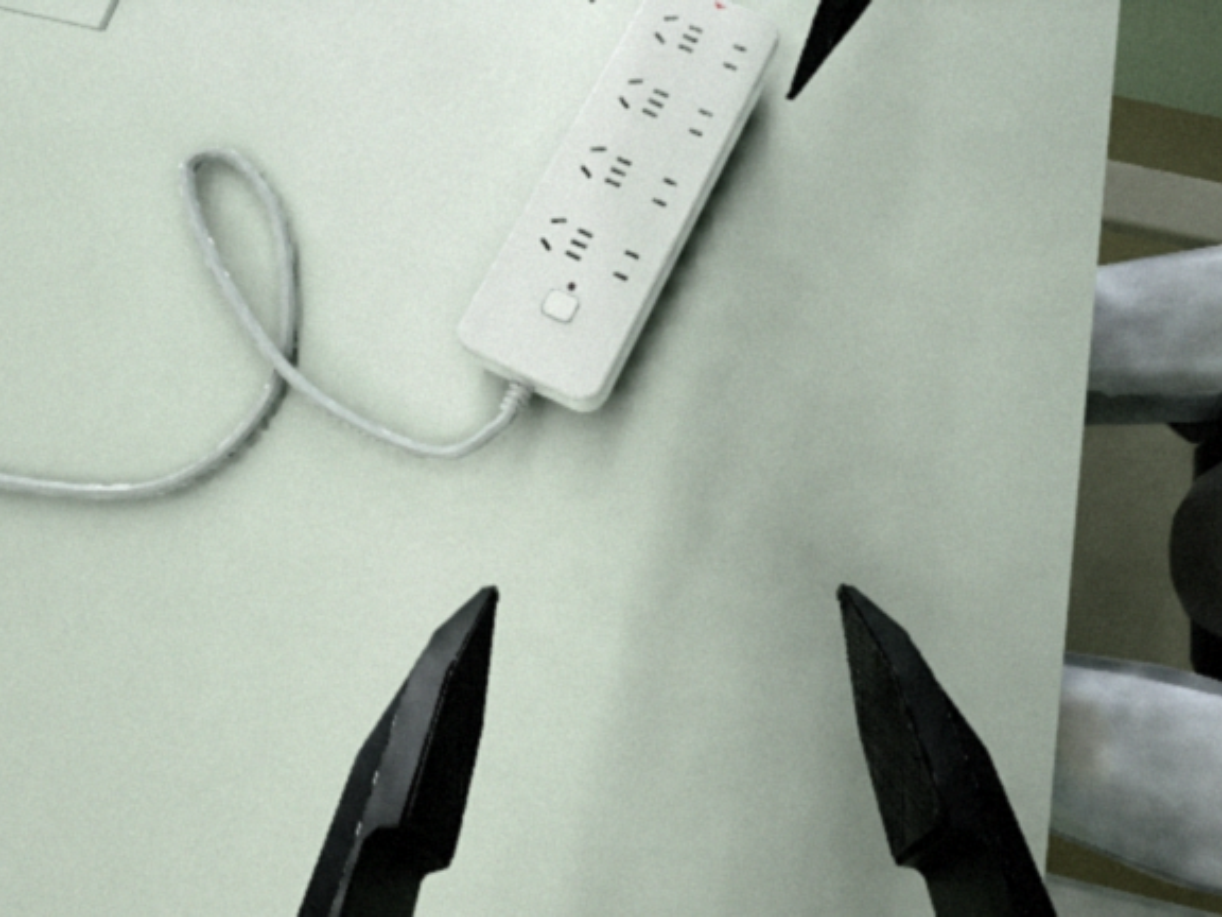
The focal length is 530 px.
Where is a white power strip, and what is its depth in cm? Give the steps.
Location: (639, 202)
Endpoints: (547, 169), (686, 239)
Apparent size = sqrt((686 - 547)**2 + (239 - 169)**2) = 156 px
Real size ~ 7.0 cm
Depth = focal length * real size / apparent size = 530 * 7.0 / 156 = 23.8 cm
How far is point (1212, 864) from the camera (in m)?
0.221
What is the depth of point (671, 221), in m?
0.236
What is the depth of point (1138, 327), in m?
0.293
